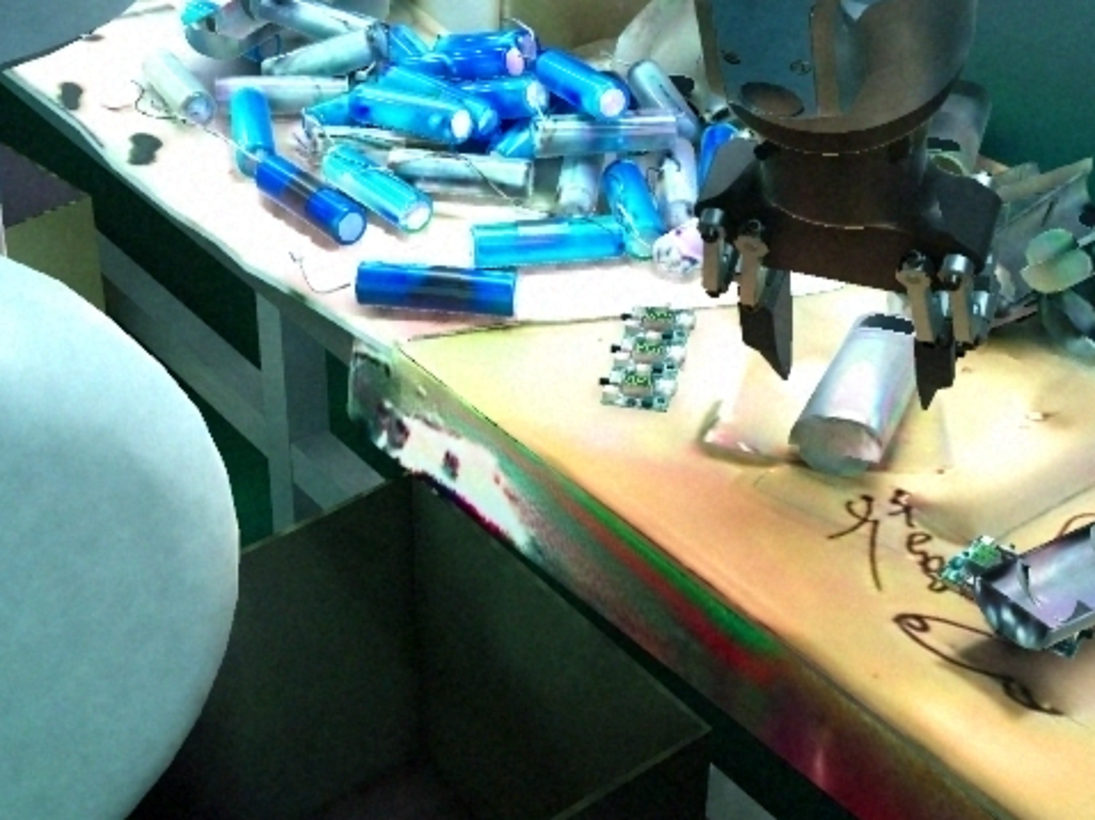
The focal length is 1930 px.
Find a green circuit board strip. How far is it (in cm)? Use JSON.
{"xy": [640, 374], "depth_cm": 73.5}
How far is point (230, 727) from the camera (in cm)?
139.4
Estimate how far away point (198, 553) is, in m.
0.37
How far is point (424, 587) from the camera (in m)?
1.46
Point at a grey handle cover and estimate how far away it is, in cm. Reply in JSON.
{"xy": [880, 388], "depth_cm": 69.8}
